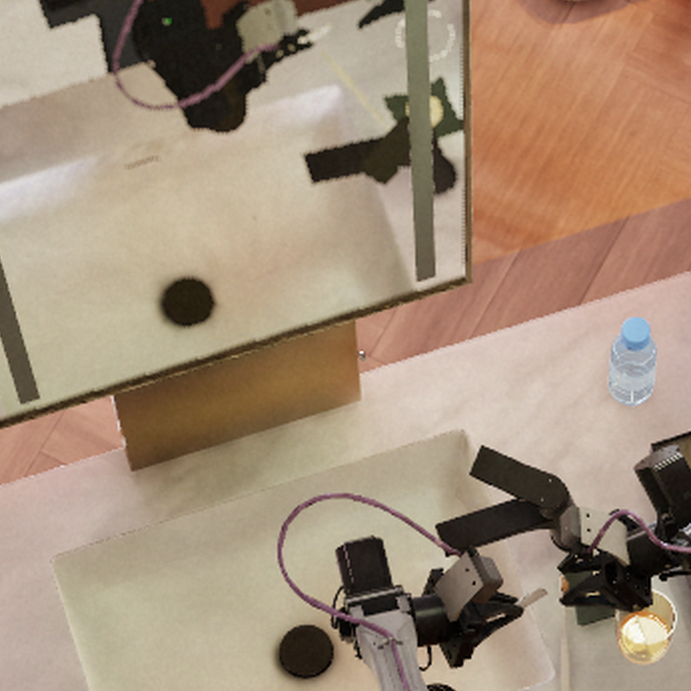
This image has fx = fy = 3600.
Q: Depth of the surface at <206, 200> from the viewer?
A: 3.88 metres
Q: camera to the surface at <192, 492> distance pls
A: 4.43 metres
Q: How far does the black faucet lever seen at <510, 476> lie from the point of view of this shot?
A: 4.24 metres
Q: Give me the range from the camera to the vanity mirror seen at <278, 154>.
A: 3.84 metres
Q: Out of the surface at <78, 670> and the surface at <180, 124>, which is closer in?
A: the surface at <180, 124>
Q: What depth would a depth sensor at the camera report for the surface at <214, 222>?
A: 3.93 metres
Q: From the camera, how far is the surface at <166, 522>?
A: 4.42 metres
